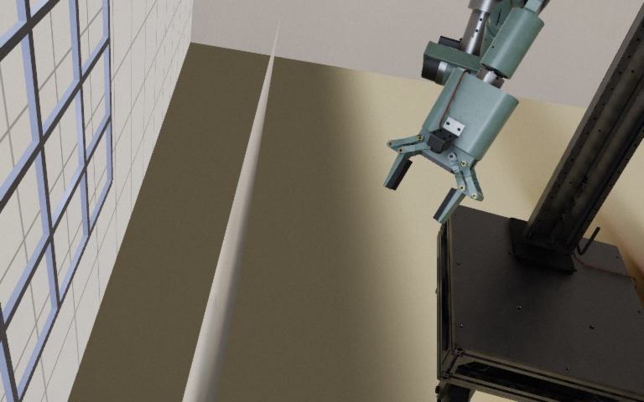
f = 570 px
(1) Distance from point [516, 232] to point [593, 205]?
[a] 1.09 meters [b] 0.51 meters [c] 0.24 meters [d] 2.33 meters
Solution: c
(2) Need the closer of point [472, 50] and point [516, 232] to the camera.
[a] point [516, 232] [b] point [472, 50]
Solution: b
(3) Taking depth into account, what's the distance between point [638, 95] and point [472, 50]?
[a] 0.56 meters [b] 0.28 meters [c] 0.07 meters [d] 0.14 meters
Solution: a
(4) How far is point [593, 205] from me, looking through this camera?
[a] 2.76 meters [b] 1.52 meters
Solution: b
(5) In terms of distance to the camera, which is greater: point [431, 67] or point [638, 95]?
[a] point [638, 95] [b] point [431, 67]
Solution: a
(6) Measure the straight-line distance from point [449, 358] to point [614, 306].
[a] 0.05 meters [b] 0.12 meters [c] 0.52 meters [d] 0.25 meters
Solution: c
